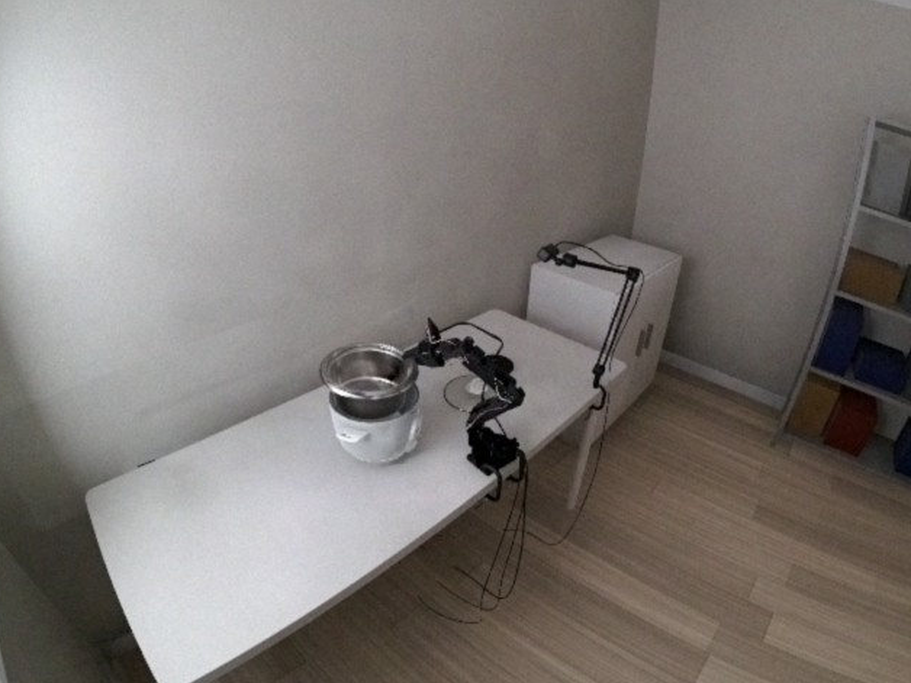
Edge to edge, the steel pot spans 204 mm.
